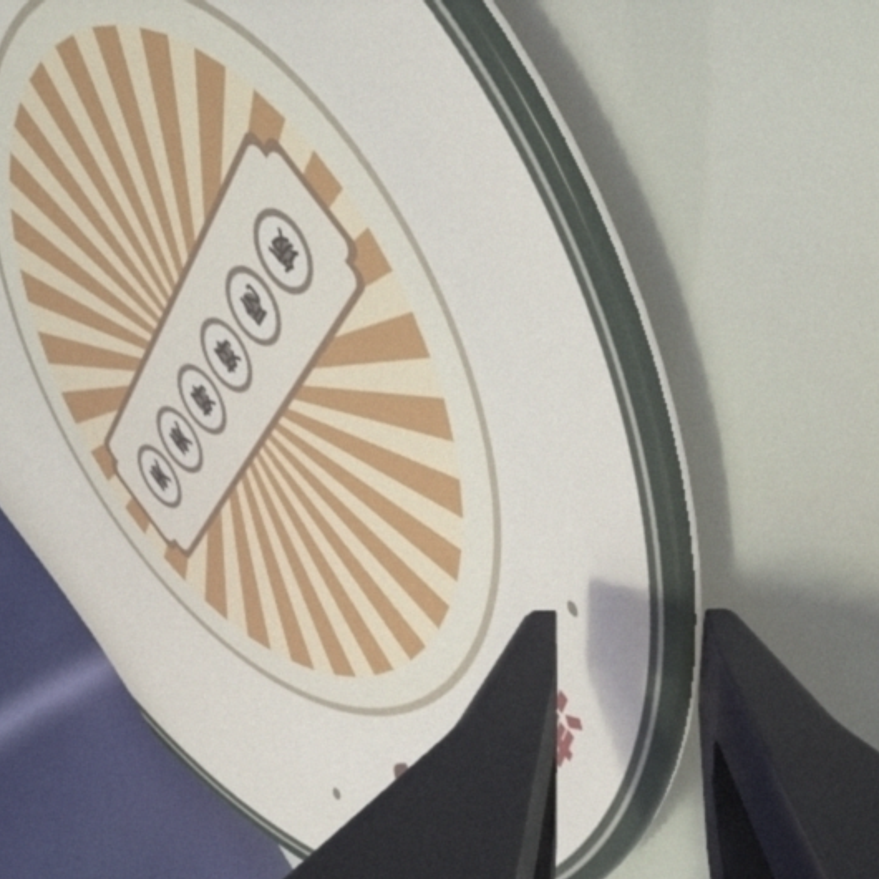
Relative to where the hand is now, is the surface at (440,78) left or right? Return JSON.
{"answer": "left"}
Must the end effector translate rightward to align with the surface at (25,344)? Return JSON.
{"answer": false}
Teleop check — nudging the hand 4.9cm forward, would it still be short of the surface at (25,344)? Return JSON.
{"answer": true}
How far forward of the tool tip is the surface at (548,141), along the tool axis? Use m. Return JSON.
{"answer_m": 0.01}
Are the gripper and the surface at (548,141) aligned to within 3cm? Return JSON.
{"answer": false}
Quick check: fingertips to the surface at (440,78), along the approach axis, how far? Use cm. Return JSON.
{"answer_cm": 2}
